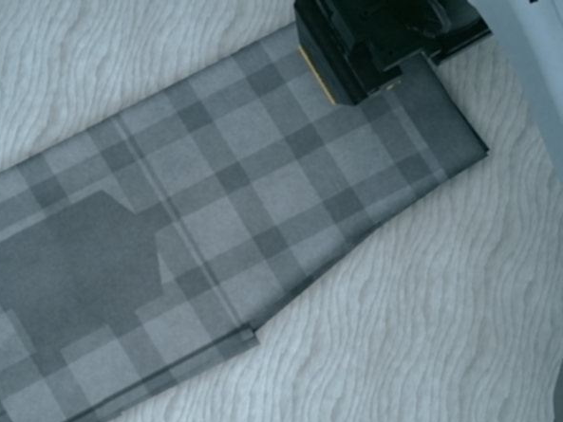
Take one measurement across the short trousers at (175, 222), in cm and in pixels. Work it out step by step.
Physical size ≈ 14.4 cm
Endpoints: (119, 112), (243, 352)
Apparent size = sqrt((243 - 119)^2 + (352 - 112)^2) = 270 px
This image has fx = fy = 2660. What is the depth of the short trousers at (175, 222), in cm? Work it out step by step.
Depth = focal length * physical size / apparent size = 2660 * 14.4 / 270 = 141.9 cm
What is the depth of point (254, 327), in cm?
132.4
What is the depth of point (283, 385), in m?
1.316
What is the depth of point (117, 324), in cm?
132.1
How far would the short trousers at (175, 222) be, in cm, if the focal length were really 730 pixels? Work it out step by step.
Depth = focal length * physical size / apparent size = 730 * 14.4 / 270 = 38.9 cm
